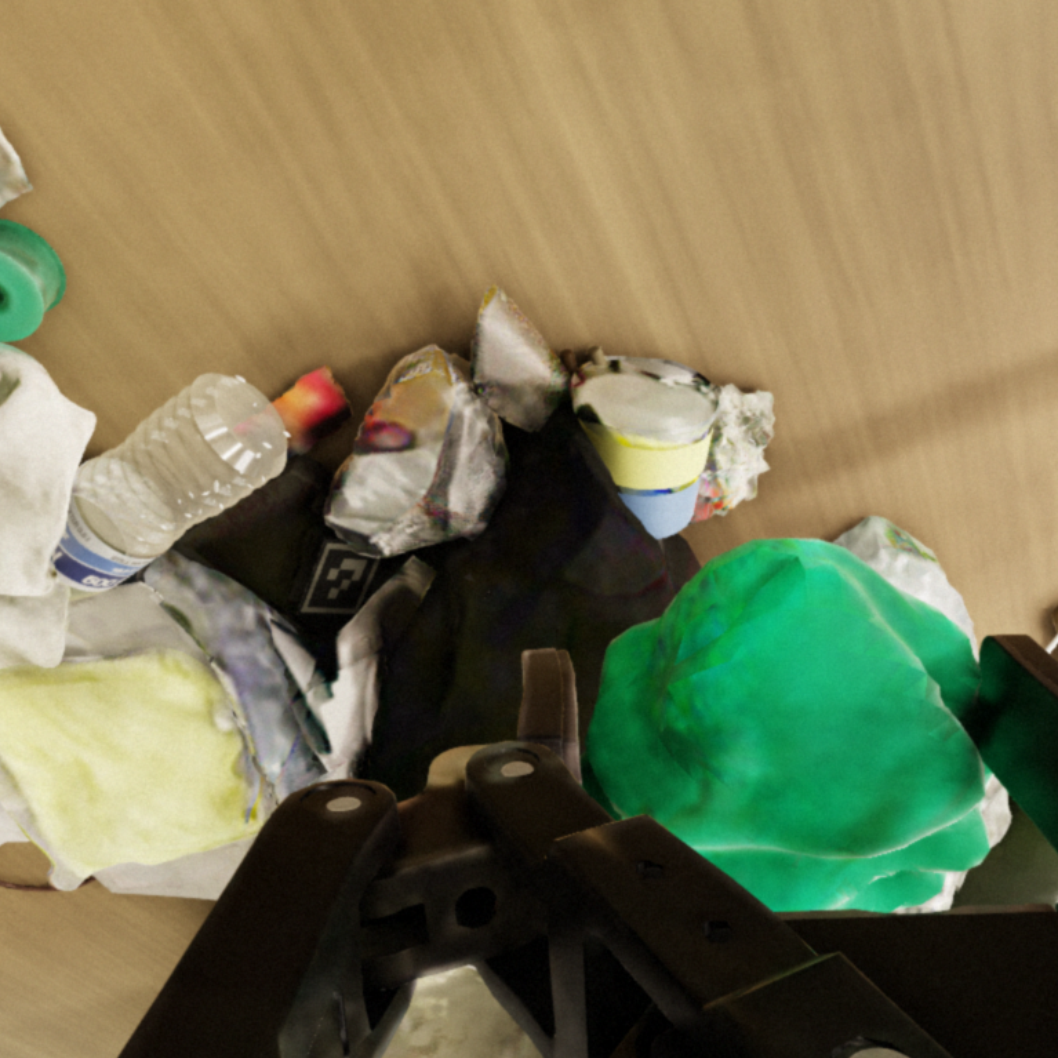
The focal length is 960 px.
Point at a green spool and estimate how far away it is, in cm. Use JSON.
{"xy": [15, 287], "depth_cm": 42.6}
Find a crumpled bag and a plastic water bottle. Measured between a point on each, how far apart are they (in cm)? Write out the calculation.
Crumpled bag: at (446, 421), depth: about 46.3 cm
Plastic water bottle: at (180, 464), depth: about 45.4 cm
Offset across the image: about 12.6 cm
Depth offset = 46.3 - 45.4 = 0.9 cm
Straight-line distance = sqrt(offset across the image^2 + depth offset^2) = sqrt(12.6^2 + 0.9^2) = 12.6 cm
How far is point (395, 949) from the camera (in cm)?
10.7
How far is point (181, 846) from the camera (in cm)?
62.3
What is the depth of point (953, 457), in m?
0.54
